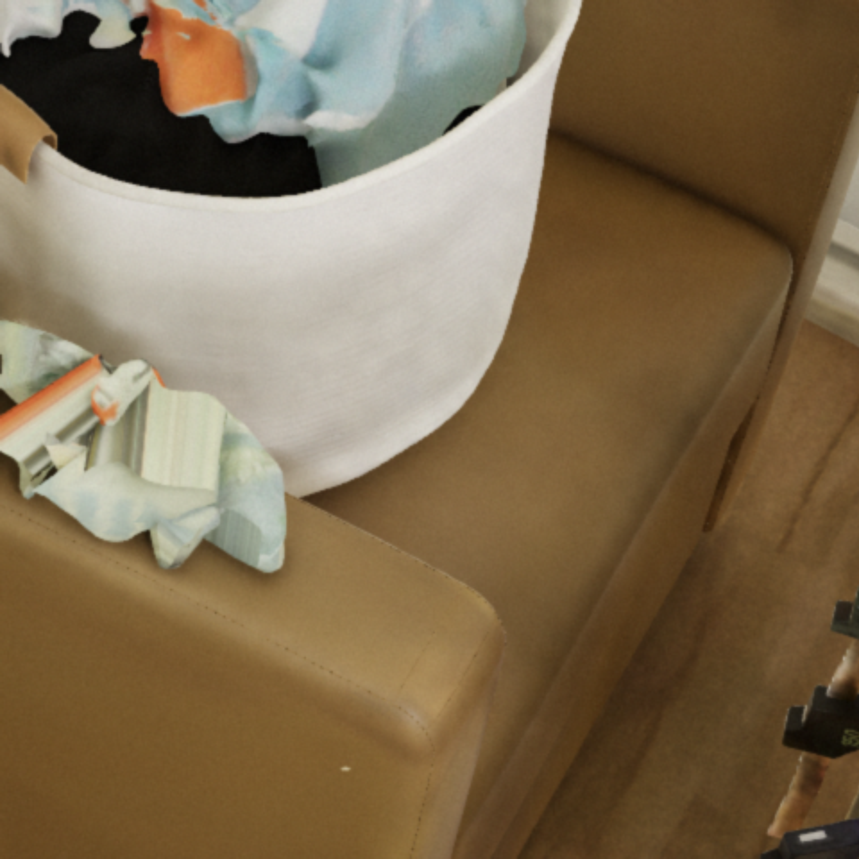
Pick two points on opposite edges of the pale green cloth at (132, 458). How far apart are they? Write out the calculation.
Actual size: about 9.0 cm
Edges: (96, 535), (167, 388)
Size in pixels = sqrt((167 - 96)^2 + (535 - 388)^2) = 163 px
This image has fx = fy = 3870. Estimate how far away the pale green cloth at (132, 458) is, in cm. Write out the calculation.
Distance = focal length * actual size / size in pixels = 3870 * 9.0 / 163 = 213.7 cm
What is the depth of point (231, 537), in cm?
213.0
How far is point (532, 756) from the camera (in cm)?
250.5
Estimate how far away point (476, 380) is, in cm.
249.4
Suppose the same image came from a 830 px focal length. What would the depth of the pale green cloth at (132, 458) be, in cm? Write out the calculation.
Distance = focal length * actual size / size in pixels = 830 * 9.0 / 163 = 45.8 cm
